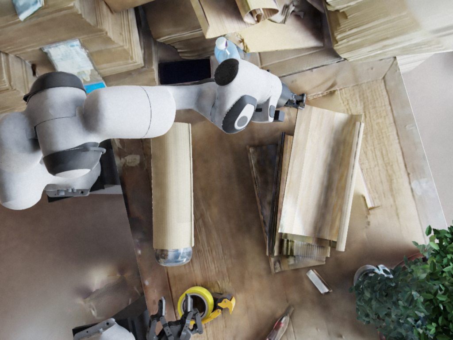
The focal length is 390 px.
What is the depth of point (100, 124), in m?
0.737
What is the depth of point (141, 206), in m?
1.327
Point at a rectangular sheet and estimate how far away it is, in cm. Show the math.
Position in the image: (319, 174)
Edge pixels: (309, 236), (330, 110)
Size in pixels = √((330 - 309)² + (236 - 110)²) = 128 px
True size ≈ 39.1 cm
Distance from the camera = focal length · true size / size in pixels = 390 · 39.1 / 128 = 119.1 cm
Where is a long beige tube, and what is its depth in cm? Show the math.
Position in the image: (173, 253)
Edge pixels: (152, 194), (192, 193)
Size in pixels = √((192 - 152)² + (194 - 193)²) = 40 px
True size ≈ 12.9 cm
Distance from the camera = focal length · true size / size in pixels = 390 · 12.9 / 40 = 125.8 cm
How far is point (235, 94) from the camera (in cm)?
91.8
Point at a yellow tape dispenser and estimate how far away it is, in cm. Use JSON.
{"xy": [205, 295], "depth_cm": 122.0}
